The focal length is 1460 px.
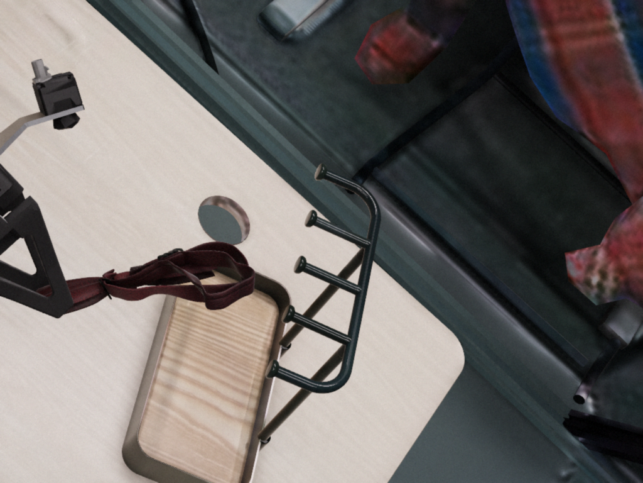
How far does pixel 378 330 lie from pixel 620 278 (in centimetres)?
66.4

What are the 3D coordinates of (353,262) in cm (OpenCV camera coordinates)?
(2.4, 1.6, 109.6)

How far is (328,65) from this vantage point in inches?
94.64

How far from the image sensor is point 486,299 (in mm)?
2312

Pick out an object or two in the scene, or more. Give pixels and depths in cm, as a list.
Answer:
- black hook rack (218, 400): 116.8 cm
- dark red bow tie (172, 260): 97.7 cm

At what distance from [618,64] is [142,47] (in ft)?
2.56

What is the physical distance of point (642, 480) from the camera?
2.22 meters

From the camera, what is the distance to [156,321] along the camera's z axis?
1187mm

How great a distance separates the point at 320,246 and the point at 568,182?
131.1 cm

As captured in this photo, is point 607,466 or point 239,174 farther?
point 607,466

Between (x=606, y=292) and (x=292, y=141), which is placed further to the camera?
(x=292, y=141)

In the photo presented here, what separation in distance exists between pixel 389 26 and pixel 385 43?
28mm

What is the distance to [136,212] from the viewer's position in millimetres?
1233

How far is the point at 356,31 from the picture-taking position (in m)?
2.48

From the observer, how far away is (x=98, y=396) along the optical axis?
1.13 metres

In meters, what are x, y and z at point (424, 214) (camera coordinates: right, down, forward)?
(0.163, -0.042, 2.312)

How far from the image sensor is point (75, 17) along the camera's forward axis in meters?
1.31

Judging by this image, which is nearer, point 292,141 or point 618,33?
point 618,33
